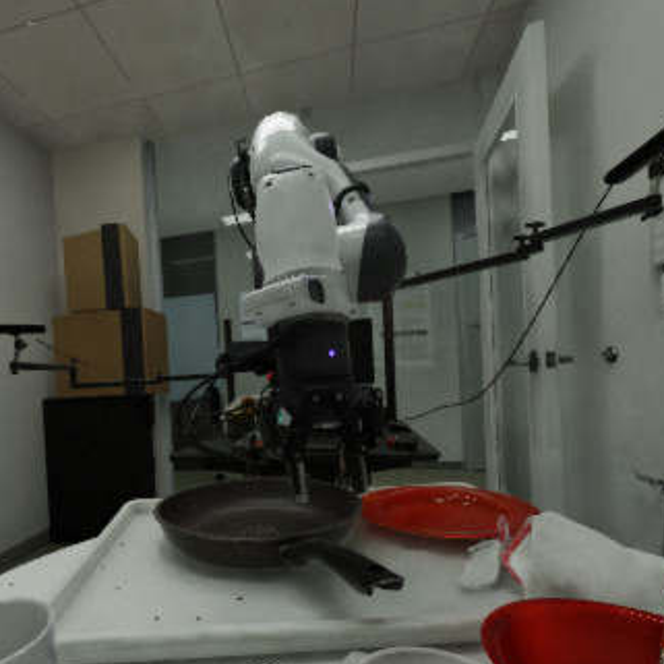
The actual distance between the pan at (253, 509) and the point at (619, 536) is close to 160 cm.
Of the point at (629, 133) and the pan at (253, 509), the more distant from the viewpoint is the point at (629, 133).
Going straight from the point at (369, 342) to the point at (629, 133) covers 105 cm.
Measured from the camera, the point at (319, 309) is 39 cm away.
The estimated depth of the point at (607, 660) from the camera is 33 cm.
When the point at (569, 396) and the point at (619, 536) are compared by distance to the camera, the closer is the point at (619, 536).
The distance separating the point at (605, 116) and the point at (319, 309) is roughly 188 cm.
